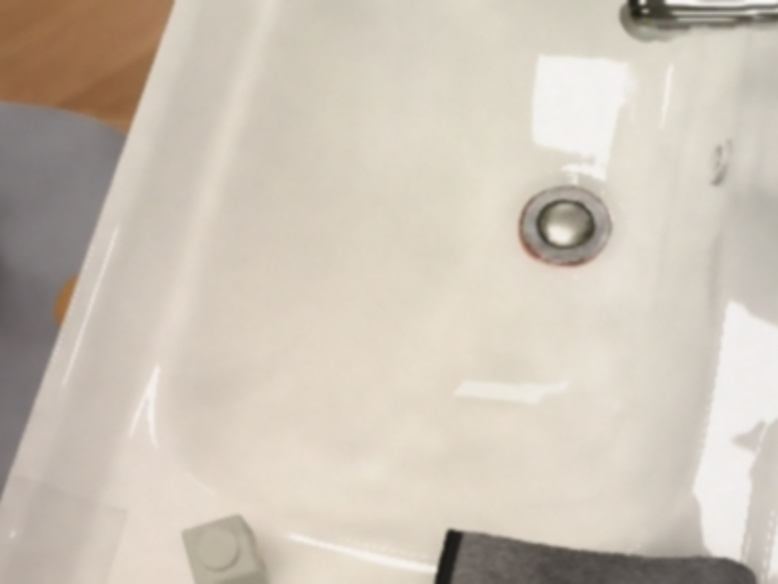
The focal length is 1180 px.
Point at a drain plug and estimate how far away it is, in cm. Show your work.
Position in the image: (570, 215)
Edges: (540, 225), (591, 225)
Apparent size = 591 - 540 = 51 px
Real size ≈ 3.4 cm
Distance from the camera = focal length * real size / apparent size = 1180 * 3.4 / 51 = 78.7 cm
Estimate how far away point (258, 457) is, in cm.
68.9
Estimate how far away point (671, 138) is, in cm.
81.6
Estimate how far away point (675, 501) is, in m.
0.610
